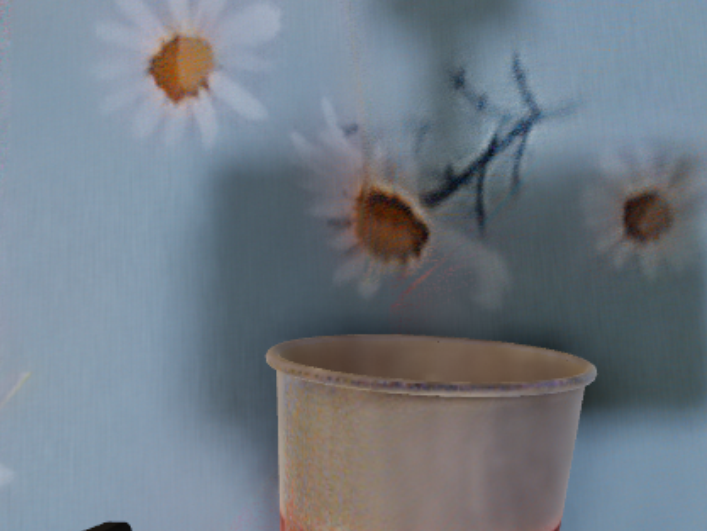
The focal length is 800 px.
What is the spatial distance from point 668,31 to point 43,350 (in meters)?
0.21

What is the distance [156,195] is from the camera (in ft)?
0.84

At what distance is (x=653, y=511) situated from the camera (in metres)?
0.22

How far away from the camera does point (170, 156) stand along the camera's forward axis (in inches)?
10.08

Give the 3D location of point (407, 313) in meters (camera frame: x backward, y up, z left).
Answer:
(-0.238, -0.013, -0.017)

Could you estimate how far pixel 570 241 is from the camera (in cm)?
23.1

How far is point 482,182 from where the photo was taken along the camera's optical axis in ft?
0.78

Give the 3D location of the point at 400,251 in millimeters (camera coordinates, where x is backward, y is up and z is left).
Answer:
(-240, 4, -15)

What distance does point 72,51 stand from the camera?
0.27 m

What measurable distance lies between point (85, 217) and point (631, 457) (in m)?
0.17

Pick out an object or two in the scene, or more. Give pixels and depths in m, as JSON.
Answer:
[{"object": "white paper cup", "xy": [462, 494], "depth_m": 0.164}]

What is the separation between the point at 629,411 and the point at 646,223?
0.06 meters

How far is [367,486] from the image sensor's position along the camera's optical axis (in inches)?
6.57

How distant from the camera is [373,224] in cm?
24.3
